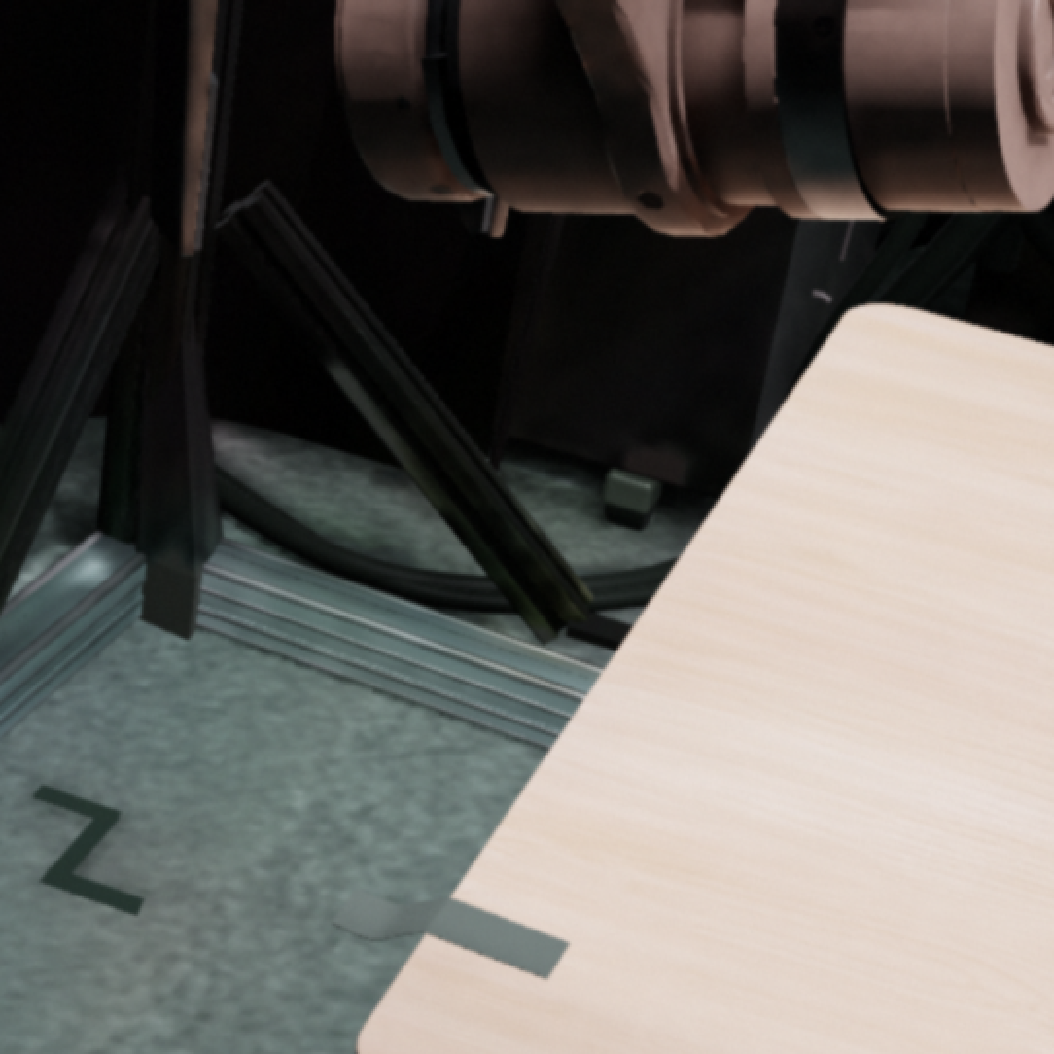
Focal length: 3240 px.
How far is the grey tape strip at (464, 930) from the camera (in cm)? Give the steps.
True span: about 6.6 cm
Endpoints: (344, 904), (563, 953)
Apparent span = sqrt((563 - 344)^2 + (953 - 904)^2) = 224 px
Distance from the camera = focal length * true span / apparent span = 3240 * 6.6 / 224 = 95.5 cm
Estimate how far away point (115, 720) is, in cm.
221.2
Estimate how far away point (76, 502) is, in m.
2.464
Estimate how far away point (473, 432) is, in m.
2.519
